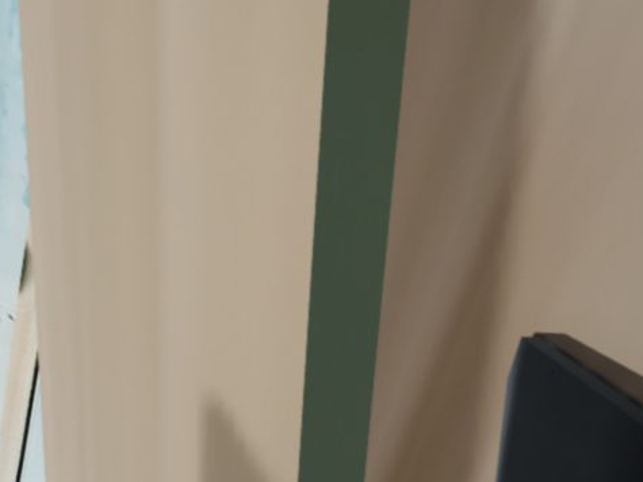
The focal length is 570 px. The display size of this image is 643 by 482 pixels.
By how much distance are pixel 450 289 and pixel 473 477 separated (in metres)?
0.045

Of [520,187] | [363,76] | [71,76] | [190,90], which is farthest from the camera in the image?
[71,76]

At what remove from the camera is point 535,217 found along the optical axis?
0.410 ft

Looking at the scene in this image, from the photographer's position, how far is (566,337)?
0.075 metres

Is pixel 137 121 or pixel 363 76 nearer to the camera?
pixel 363 76

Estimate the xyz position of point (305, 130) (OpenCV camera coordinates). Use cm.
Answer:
(-0.3, -1.5, 8.0)

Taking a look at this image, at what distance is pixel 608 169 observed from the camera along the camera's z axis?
11.8cm

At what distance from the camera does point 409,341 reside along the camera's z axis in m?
0.142

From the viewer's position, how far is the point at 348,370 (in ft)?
0.294

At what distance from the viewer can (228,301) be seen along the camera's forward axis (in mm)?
98

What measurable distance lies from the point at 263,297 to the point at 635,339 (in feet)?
0.246

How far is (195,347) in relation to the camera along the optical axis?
0.109m

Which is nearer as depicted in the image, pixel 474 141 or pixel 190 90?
pixel 190 90

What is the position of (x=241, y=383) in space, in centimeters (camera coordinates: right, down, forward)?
(-1.4, 2.5, 9.7)

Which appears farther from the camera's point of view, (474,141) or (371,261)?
(474,141)

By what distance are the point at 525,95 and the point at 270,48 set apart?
6.2 centimetres

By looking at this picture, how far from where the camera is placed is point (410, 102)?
136 millimetres

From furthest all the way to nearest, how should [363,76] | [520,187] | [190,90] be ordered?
[520,187] > [190,90] > [363,76]

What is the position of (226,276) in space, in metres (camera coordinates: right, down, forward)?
(-0.017, 0.006, 0.098)

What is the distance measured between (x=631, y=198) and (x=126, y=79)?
0.104 metres

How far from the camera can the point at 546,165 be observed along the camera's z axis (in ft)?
0.404

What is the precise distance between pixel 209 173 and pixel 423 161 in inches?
2.19

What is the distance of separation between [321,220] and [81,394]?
12.6cm
